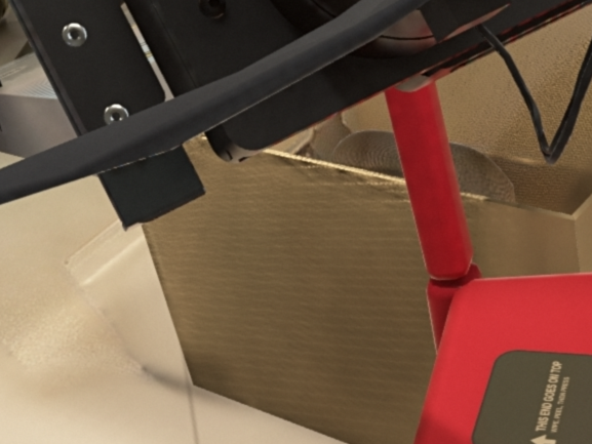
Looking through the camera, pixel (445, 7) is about 0.252 metres away.
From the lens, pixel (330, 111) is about 0.290 metres away.
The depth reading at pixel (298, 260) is 0.902 metres.
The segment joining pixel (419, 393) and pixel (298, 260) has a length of 0.117 metres.
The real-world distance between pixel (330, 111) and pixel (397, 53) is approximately 0.020 metres.
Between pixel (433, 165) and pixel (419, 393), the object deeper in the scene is pixel (419, 393).
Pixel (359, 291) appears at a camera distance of 0.880 metres.
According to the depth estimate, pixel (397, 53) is 0.294 metres from the camera.
